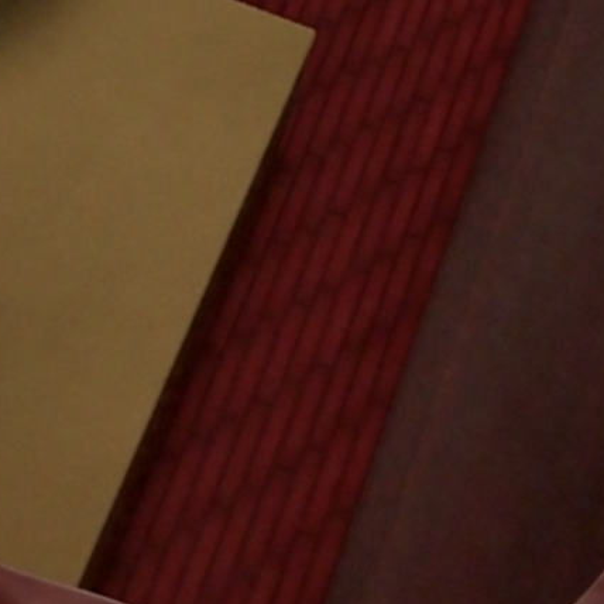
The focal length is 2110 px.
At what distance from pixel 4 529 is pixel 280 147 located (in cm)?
13.1

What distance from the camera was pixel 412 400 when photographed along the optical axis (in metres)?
0.379

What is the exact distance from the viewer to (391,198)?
0.435 meters

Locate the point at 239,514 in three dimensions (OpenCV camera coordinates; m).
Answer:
(-0.011, 0.039, 0.385)

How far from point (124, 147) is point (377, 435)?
0.072 meters

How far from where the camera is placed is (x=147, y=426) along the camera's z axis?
0.353 metres

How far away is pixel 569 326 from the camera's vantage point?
273 mm

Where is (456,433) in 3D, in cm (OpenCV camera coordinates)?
(2.3, 2.0, 31.8)

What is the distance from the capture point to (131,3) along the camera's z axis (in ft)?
1.329

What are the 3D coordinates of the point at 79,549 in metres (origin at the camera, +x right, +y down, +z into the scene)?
(-0.035, 0.039, 0.336)

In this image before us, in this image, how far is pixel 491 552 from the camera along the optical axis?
262 millimetres

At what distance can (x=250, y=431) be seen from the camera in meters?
0.396

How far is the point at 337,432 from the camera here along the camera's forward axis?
39.8 cm

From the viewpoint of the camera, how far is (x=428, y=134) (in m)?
0.447
